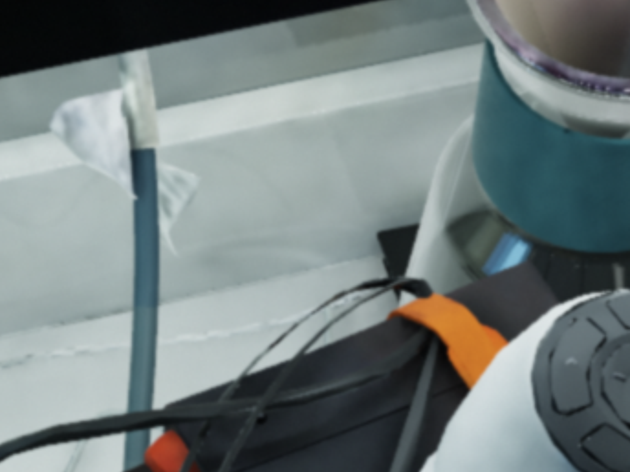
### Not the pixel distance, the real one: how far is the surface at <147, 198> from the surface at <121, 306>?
Straight line: 0.27 m.

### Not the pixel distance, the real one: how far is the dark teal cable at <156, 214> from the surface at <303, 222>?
Straight line: 0.27 m.

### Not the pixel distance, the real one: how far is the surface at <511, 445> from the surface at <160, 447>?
Straight line: 0.19 m.

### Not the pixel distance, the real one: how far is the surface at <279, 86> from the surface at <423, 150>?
Straight line: 0.07 m.

